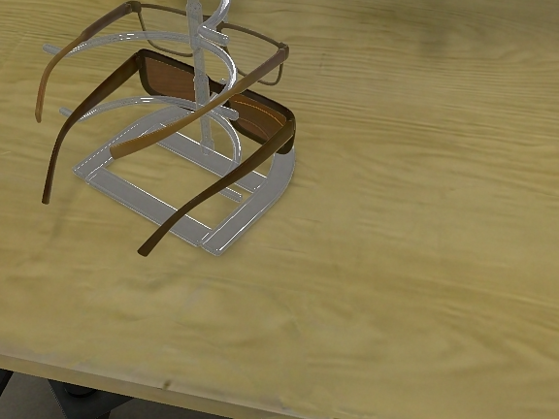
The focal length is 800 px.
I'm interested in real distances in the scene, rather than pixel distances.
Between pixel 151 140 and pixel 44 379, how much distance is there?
1.00 metres

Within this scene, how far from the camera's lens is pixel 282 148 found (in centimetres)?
57.9

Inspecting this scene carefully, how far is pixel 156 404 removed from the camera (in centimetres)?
130.5

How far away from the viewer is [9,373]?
1.16 meters

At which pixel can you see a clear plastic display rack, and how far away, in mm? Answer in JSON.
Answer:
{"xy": [99, 179], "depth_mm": 595}

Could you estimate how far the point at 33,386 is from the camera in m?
1.33

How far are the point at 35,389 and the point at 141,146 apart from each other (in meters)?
0.99

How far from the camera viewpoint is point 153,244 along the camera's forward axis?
19.75 inches

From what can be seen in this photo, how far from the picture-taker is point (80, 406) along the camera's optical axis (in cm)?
114.3

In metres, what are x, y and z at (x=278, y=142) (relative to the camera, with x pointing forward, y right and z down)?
(0.548, -0.001, -0.046)

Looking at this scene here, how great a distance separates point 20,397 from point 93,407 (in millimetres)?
231

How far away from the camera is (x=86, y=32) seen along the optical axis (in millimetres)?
541

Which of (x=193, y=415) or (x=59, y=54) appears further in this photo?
(x=193, y=415)

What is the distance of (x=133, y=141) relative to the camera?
1.468 feet

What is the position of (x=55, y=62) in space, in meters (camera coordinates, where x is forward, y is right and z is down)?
(0.515, -0.145, -0.095)

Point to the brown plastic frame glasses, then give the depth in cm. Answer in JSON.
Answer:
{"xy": [251, 110], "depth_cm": 58.2}

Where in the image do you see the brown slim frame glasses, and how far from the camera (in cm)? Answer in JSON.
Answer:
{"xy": [263, 54], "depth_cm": 54.0}

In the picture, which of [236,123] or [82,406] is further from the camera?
[82,406]

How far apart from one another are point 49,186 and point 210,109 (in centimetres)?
13.8

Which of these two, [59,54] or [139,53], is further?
[139,53]
